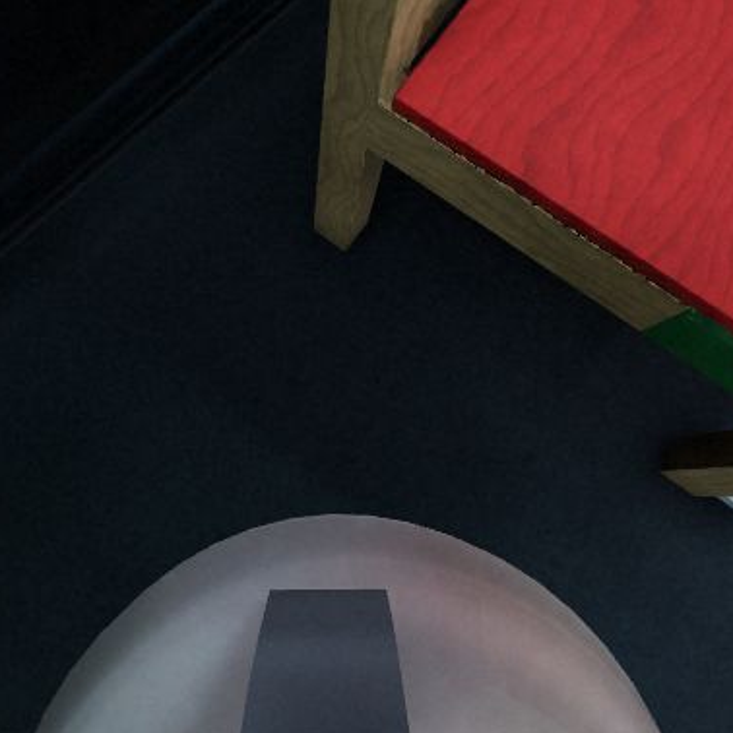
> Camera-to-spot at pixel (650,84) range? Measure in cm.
21.2 cm
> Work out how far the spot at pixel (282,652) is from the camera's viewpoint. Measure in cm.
10.5 cm
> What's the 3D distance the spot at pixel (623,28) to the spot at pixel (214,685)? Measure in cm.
19.4 cm
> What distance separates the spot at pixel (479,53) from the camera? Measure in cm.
20.9 cm
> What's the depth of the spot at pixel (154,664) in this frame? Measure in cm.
12.8 cm
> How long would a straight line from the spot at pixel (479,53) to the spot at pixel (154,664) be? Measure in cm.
17.0 cm
